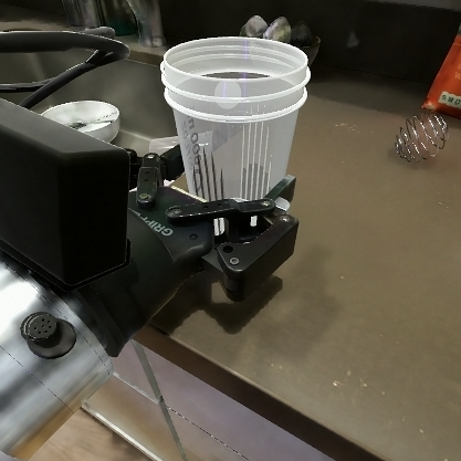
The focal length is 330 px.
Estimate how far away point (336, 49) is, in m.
0.615
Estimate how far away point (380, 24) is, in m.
0.560
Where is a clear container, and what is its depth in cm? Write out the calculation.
Position in the image: (251, 133)
Edges: (175, 124), (298, 112)
Size in pixels = sqrt((298 - 175)**2 + (124 - 112)**2) = 124 px
Real size ~ 7.8 cm
Distance from the camera = focal length * real size / size in pixels = 330 * 7.8 / 124 = 20.8 cm
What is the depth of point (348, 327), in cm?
22.6
